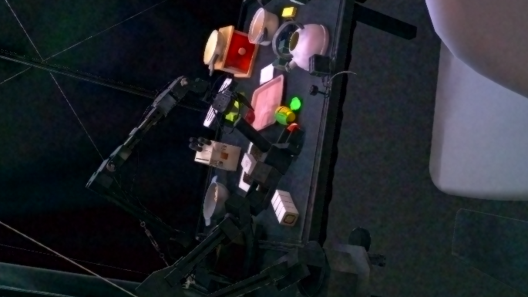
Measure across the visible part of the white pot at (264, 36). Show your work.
True size ~ 11.0 cm
Edge pixels: (255, 43), (271, 12)
Size in the image = sqrt((271 - 255)**2 + (43 - 12)**2) = 35 px
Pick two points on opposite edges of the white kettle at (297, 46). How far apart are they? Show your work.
True size ~ 14.3 cm
Edge pixels: (272, 46), (328, 46)
Size in the image = 328 - 272 = 56 px
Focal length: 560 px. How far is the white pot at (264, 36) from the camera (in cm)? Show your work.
Distance = focal length * true size / size in the image = 560 * 11.0 / 35 = 176.0 cm
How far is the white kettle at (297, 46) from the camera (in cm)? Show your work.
Distance = focal length * true size / size in the image = 560 * 14.3 / 56 = 143.0 cm
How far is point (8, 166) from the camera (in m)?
1.73
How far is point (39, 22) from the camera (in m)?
1.84
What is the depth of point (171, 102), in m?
1.50
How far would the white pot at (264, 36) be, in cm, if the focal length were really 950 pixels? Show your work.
Distance = focal length * true size / size in the image = 950 * 11.0 / 35 = 298.6 cm
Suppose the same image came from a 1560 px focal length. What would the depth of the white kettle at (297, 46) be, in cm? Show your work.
Distance = focal length * true size / size in the image = 1560 * 14.3 / 56 = 398.4 cm
